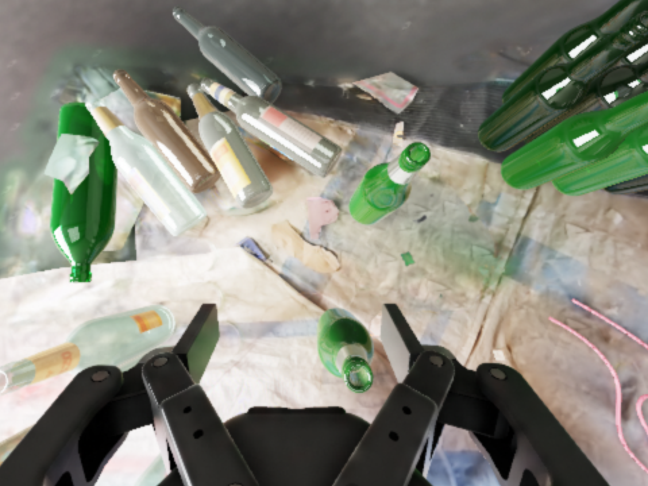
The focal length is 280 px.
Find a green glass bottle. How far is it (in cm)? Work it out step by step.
Pixel: (366, 200)
Edges: (379, 164), (404, 203)
Size in the image = √((404 - 379)² + (203 - 164)²) = 46 px
Actual size ≈ 6.4 cm
Distance = focal length × actual size / size in the image = 280 × 6.4 / 46 = 39.0 cm
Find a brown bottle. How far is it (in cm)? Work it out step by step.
Pixel: (180, 154)
Edges: (115, 71), (211, 186)
Size in the image = √((211 - 115)² + (186 - 71)²) = 150 px
Actual size ≈ 26.8 cm
Distance = focal length × actual size / size in the image = 280 × 26.8 / 150 = 50.0 cm
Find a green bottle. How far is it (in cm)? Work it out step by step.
Pixel: (80, 159)
Edges: (81, 102), (81, 283)
Size in the image = 283 - 102 = 181 px
Actual size ≈ 30.2 cm
Distance = focal length × actual size / size in the image = 280 × 30.2 / 181 = 46.7 cm
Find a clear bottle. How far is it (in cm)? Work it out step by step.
Pixel: (151, 174)
Edges: (90, 99), (191, 227)
Size in the image = √((191 - 90)² + (227 - 99)²) = 163 px
Actual size ≈ 26.7 cm
Distance = focal length × actual size / size in the image = 280 × 26.7 / 163 = 45.9 cm
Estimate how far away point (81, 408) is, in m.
0.082
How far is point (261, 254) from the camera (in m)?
0.523
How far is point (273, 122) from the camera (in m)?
0.500
